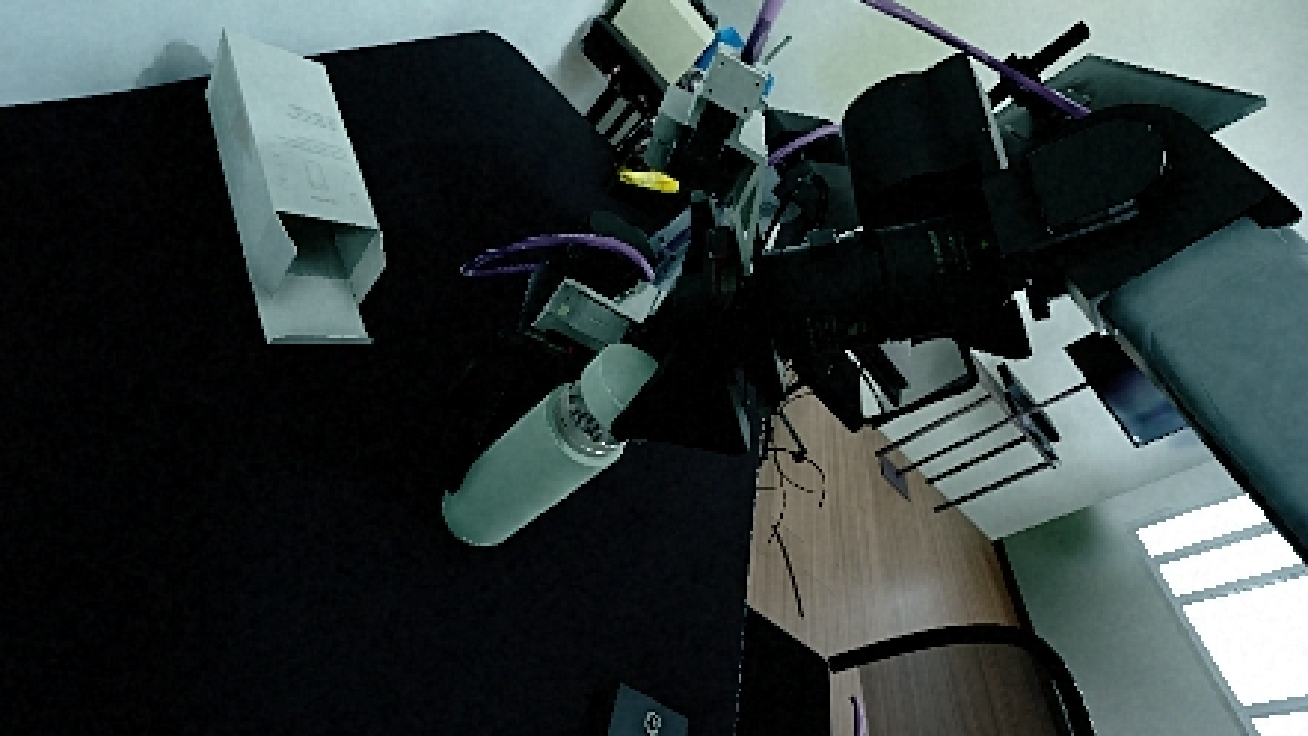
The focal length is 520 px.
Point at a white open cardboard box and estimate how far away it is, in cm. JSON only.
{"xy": [295, 188], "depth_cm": 36.7}
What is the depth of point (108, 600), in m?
0.255
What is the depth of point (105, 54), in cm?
37.5
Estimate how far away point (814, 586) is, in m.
1.984
